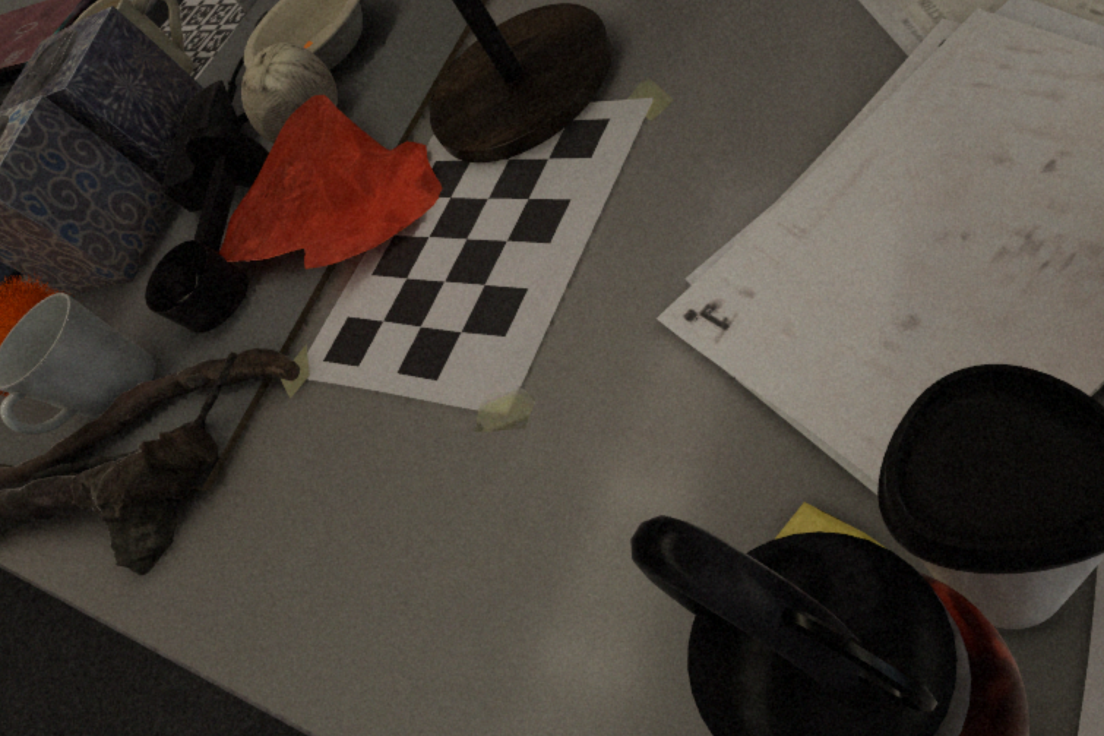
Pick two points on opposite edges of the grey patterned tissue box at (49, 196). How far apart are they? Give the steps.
Real size ~ 15.9 cm
Edge pixels: (11, 267), (88, 128)
Size in pixels = sqrt((88 - 11)**2 + (267 - 128)**2) = 159 px
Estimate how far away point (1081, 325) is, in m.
0.366
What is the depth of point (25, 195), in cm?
65.8
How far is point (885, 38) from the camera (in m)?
0.513
